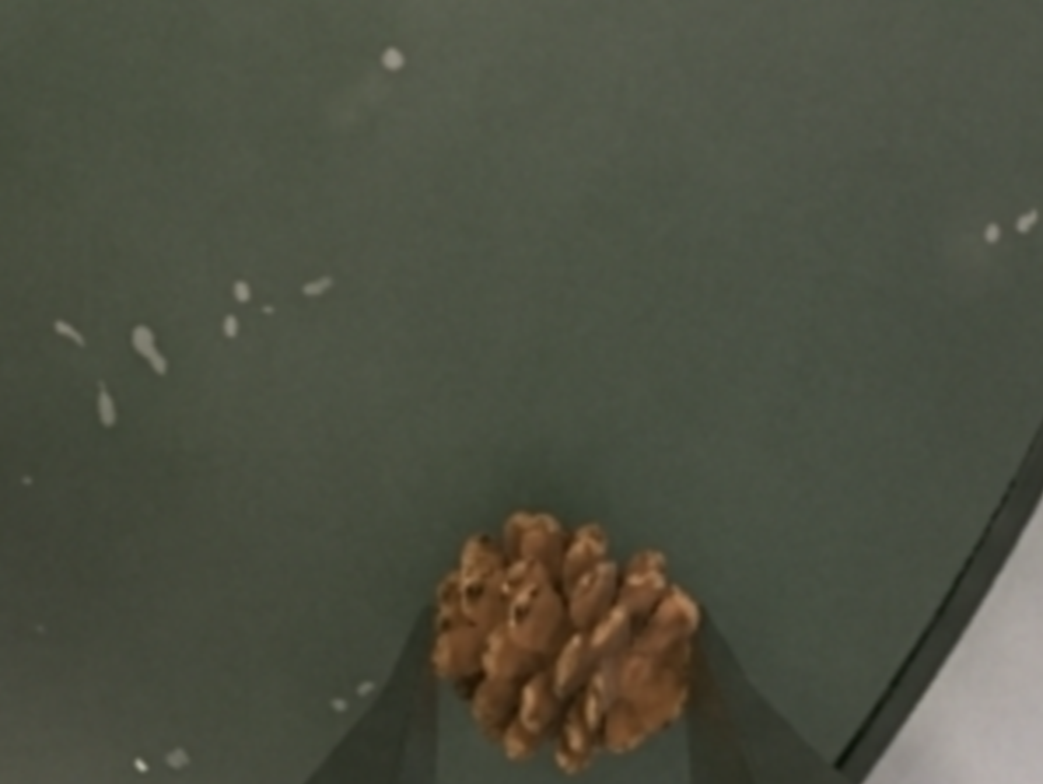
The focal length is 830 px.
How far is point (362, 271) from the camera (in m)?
0.168
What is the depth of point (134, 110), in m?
0.150
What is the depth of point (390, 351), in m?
0.177
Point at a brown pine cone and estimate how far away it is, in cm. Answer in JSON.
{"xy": [561, 670], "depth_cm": 13.9}
